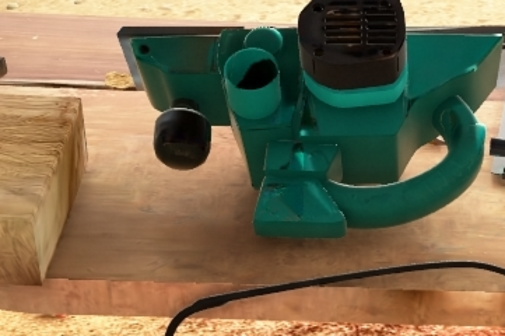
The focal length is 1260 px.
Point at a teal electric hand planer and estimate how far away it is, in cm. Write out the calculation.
Pixel: (364, 81)
Endpoints: (152, 143), (487, 96)
Size in the image = √((487 - 152)² + (143 - 96)²) = 338 px
Actual size ≈ 26.7 cm
Distance = focal length × actual size / size in the image = 1260 × 26.7 / 338 = 99.5 cm
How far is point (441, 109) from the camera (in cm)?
98.1
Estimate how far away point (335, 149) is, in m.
0.952
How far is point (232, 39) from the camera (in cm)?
96.2
